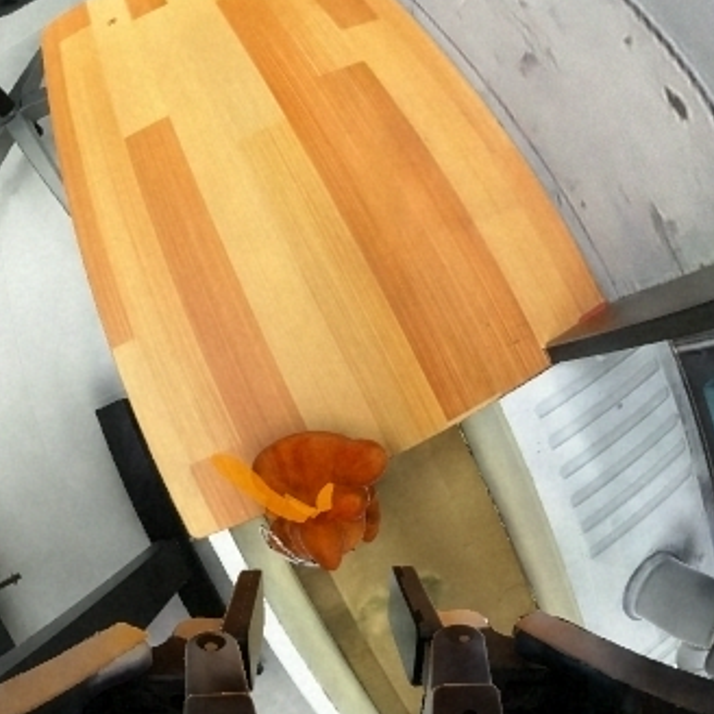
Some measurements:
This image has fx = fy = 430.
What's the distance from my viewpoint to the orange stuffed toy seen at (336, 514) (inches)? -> It's 6.7 in away.
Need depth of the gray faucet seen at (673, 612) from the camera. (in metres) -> It's roughly 0.160 m from the lens.
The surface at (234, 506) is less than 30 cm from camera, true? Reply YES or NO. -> YES.
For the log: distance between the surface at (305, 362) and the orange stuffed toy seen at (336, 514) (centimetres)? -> About 7.1 cm.
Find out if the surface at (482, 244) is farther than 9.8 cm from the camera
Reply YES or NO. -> YES.
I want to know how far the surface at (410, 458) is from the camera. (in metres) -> About 0.297 m.
